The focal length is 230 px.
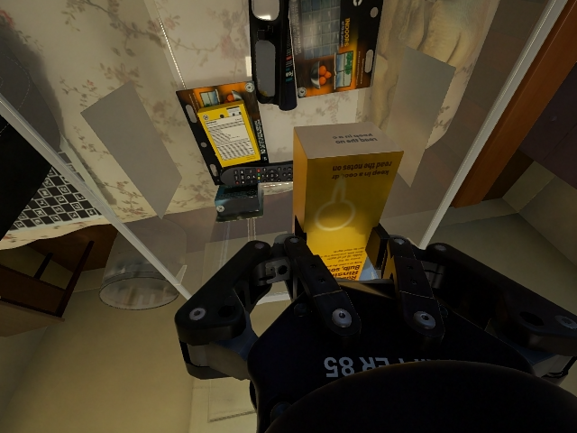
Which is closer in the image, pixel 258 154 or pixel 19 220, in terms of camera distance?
pixel 258 154

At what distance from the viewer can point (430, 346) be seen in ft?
0.223

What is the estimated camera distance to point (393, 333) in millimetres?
75

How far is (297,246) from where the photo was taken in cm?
11.9

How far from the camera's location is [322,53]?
360mm

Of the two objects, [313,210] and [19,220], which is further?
[19,220]

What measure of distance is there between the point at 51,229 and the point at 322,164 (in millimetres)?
815

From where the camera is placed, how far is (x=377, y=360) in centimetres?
6.6

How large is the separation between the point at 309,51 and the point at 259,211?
0.298m

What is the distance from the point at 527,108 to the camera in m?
0.384

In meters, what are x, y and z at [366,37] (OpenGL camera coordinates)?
(0.117, 0.269, -0.347)

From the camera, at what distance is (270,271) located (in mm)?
120

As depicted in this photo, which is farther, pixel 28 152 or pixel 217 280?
pixel 28 152

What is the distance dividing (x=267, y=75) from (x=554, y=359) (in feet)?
1.366

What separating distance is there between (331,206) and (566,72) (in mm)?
496

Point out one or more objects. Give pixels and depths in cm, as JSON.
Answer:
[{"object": "black rectangular slab", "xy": [271, 85], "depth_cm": 37.4}, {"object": "flat rectangular package", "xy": [229, 93], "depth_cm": 38.9}, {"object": "black remote", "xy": [241, 174], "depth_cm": 47.4}, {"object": "yellow box", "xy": [238, 130], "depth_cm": 41.3}, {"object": "flat printed package", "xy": [332, 41], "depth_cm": 35.0}]

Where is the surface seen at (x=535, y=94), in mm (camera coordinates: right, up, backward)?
(390, 193, -366)

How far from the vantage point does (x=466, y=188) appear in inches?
20.42
